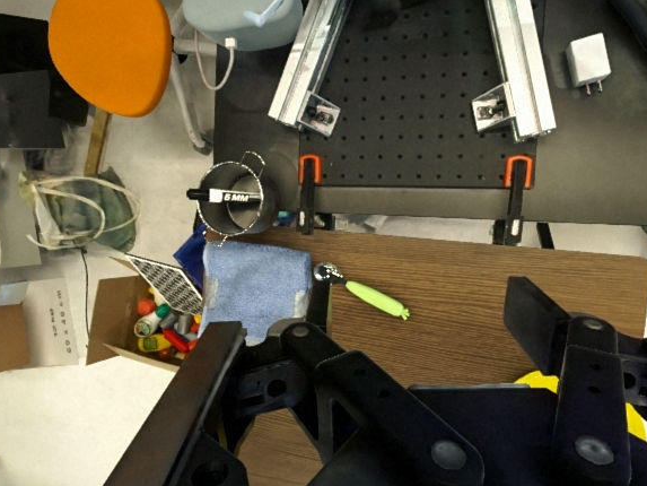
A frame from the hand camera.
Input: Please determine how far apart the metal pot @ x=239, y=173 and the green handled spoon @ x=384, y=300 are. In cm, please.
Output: Approximately 27.6 cm.
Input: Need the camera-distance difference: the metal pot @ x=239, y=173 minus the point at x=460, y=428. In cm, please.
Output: About 51.0 cm.
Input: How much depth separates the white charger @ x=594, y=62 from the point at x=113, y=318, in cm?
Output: The gap is 85.5 cm.
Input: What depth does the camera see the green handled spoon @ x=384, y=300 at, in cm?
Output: Roughly 55.8 cm.
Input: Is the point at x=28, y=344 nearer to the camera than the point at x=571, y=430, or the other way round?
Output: I'd say the point at x=571, y=430.
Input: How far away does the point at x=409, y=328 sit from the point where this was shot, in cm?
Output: 56.4 cm or so.
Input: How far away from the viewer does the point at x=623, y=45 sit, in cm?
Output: 45.3 cm.
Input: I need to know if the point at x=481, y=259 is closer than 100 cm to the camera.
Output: yes
